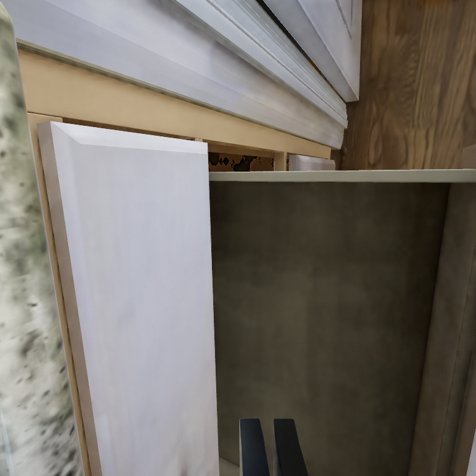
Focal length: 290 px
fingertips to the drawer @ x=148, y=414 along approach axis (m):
0.118
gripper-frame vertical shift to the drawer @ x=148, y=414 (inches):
down by 2.4
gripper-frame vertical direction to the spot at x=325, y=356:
down
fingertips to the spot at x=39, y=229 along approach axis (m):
0.021
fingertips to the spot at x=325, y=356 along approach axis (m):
0.386
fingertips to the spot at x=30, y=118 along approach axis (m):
0.050
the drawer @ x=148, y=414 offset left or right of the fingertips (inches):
left by 3.1
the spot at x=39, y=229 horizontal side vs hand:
left
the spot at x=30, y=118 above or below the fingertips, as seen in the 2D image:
above
